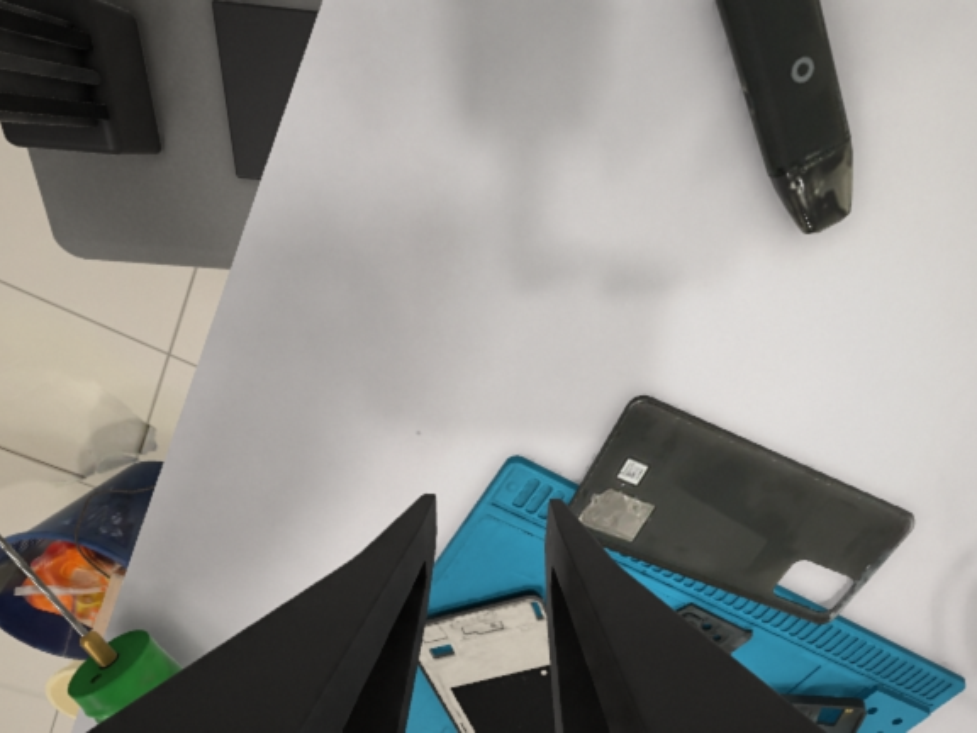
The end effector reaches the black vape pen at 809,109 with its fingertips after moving 4in to the right, 4in up and 3in forward.
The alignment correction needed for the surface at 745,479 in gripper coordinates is 4in to the right and 2in down.
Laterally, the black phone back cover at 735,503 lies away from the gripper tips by 4in to the right.
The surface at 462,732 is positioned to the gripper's left.
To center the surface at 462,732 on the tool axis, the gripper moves 1in to the left and 8in down.
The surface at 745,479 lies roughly 6in from the fingertips.
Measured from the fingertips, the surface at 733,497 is 6in away.
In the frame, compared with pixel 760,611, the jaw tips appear higher.
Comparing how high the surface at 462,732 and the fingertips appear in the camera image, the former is lower.
